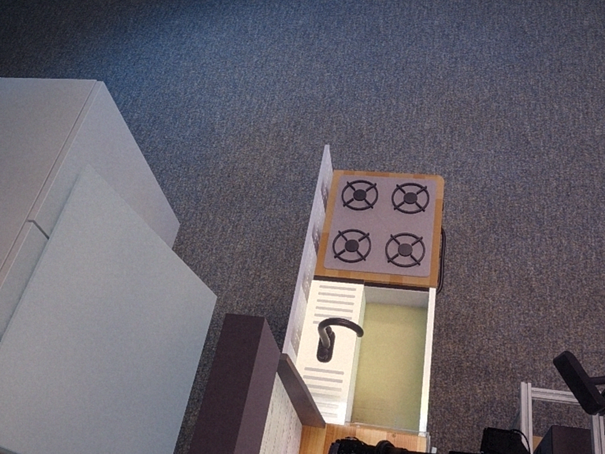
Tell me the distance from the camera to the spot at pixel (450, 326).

The depth is 1.85 m.

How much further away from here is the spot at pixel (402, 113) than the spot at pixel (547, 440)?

The spot at pixel (402, 113) is farther by 1.10 m.

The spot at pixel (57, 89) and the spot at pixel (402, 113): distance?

Roughly 1.28 m.

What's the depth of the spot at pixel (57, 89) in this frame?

Close to 1.61 m.

